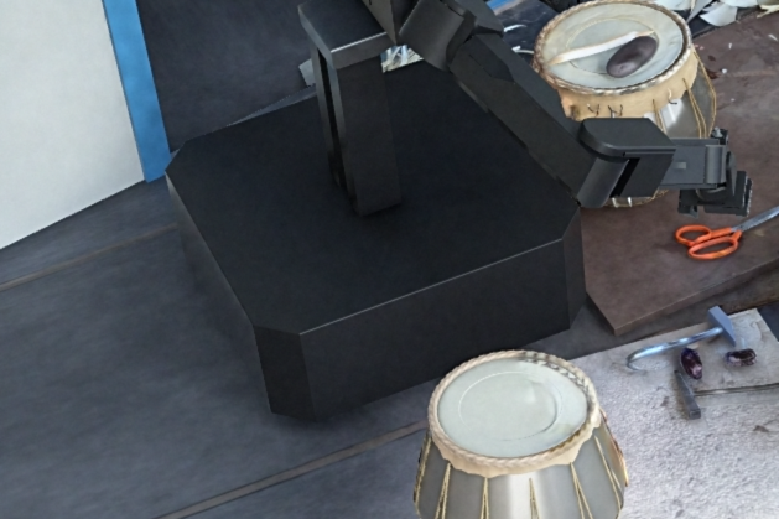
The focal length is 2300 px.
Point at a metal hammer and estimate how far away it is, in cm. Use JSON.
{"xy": [725, 326], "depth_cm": 393.8}
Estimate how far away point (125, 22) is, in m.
4.323
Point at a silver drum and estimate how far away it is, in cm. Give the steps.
Position in the image: (499, 420)
Endpoints: (421, 447), (625, 487)
Size in the image = √((625 − 421)² + (487 − 447)²) = 208 px
Real size ≈ 32.3 cm
Distance from the camera = focal length × real size ÷ size in the image = 2300 × 32.3 ÷ 208 = 357.2 cm
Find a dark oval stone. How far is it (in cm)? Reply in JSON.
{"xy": [640, 53], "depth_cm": 403.9}
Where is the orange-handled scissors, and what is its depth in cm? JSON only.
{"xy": [772, 211], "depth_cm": 420.1}
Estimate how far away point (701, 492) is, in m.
3.712
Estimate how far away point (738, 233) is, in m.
4.170
